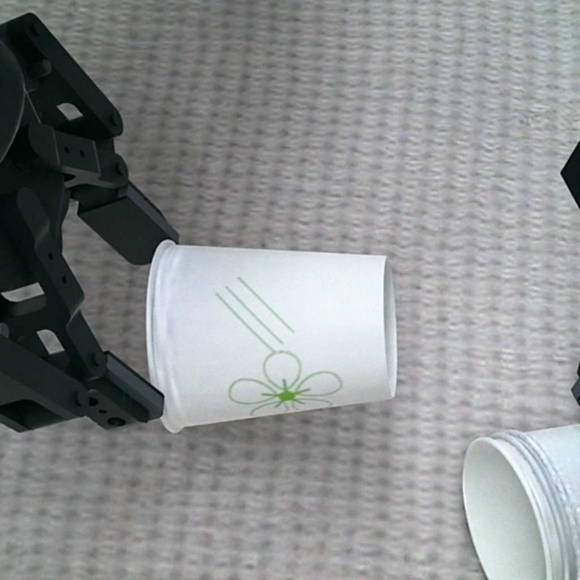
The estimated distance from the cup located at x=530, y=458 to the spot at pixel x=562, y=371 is 10.6 cm.
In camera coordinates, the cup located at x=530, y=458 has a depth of 53.6 cm.
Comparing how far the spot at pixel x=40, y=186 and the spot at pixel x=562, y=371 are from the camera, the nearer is the spot at pixel x=40, y=186.
